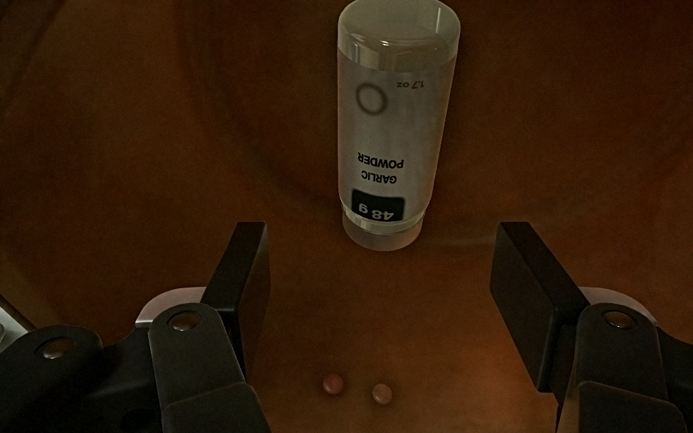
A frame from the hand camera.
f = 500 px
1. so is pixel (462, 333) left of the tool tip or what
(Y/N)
N.
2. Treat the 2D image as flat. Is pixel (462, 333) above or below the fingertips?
Below.
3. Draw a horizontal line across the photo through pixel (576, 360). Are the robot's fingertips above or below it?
Above.
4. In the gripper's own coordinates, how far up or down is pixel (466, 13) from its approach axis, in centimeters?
5.1 centimeters up.
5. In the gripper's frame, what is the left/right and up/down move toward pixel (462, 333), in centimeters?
4.6 centimeters right / 9.0 centimeters down.
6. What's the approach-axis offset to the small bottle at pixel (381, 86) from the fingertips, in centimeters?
5.7 centimeters.
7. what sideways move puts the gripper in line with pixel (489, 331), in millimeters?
59 millimeters right.
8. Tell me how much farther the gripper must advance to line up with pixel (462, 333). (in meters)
0.075 meters.
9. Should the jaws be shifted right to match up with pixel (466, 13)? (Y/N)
Y.
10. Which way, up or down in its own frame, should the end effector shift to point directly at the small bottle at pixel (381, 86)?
Up.
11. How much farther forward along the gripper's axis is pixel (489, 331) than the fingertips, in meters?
0.073 meters.
